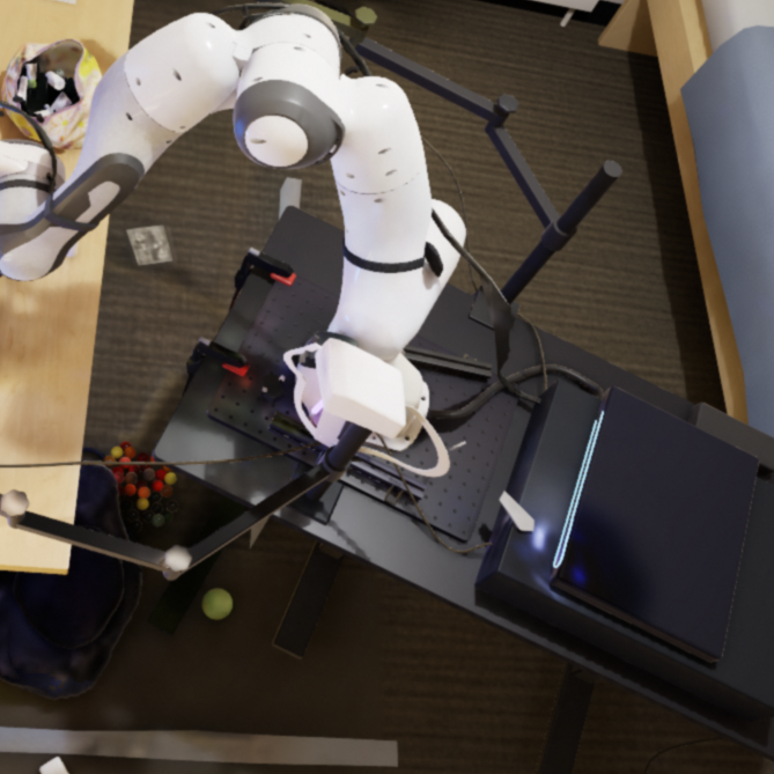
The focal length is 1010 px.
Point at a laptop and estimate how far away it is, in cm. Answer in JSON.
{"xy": [649, 513], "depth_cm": 154.9}
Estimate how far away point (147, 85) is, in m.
1.113
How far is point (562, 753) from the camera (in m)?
2.182
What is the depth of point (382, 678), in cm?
226.2
